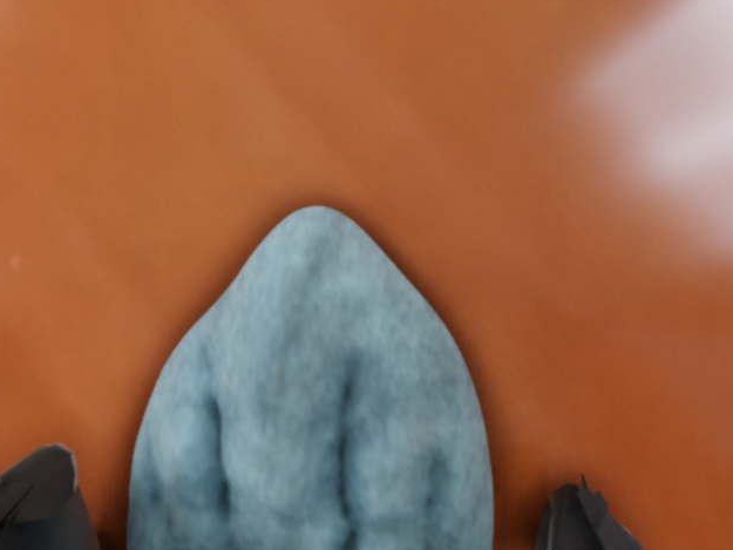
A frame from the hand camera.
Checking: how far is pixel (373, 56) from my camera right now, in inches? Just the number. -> 3.8
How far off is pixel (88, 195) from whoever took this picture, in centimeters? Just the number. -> 9.2
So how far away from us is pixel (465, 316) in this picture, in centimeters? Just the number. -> 9.6
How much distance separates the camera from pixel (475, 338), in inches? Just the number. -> 3.8
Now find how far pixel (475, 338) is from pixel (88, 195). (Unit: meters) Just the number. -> 0.111
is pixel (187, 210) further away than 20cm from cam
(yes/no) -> No.
